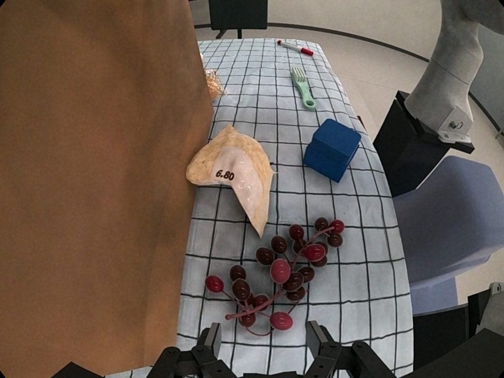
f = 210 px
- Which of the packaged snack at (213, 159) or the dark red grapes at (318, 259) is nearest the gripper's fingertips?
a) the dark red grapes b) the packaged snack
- a
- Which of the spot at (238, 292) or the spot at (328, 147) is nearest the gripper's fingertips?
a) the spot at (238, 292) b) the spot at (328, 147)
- a
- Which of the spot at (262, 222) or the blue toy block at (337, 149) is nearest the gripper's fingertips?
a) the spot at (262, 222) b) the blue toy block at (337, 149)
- a
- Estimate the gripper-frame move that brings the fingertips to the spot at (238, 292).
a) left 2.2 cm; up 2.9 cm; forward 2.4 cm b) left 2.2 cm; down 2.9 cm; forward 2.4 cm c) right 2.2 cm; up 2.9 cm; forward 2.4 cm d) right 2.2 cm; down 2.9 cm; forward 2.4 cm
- a
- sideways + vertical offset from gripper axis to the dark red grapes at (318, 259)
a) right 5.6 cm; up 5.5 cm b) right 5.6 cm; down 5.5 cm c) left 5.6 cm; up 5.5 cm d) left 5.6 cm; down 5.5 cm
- a
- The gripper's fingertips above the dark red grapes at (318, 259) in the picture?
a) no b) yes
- a
